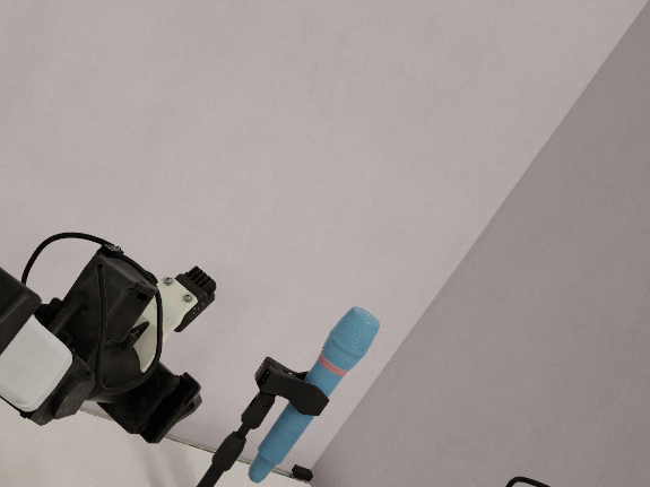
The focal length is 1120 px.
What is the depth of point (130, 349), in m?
0.957
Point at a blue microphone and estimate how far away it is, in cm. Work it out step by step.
Position in the image: (356, 338)
Edge pixels: (318, 387), (368, 311)
Apparent size = √((368 - 318)² + (387 - 311)²) = 91 px
Actual size ≈ 9.8 cm
Depth = focal length × actual size / apparent size = 1120 × 9.8 / 91 = 120.6 cm
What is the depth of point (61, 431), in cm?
137.1
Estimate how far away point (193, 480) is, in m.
1.449
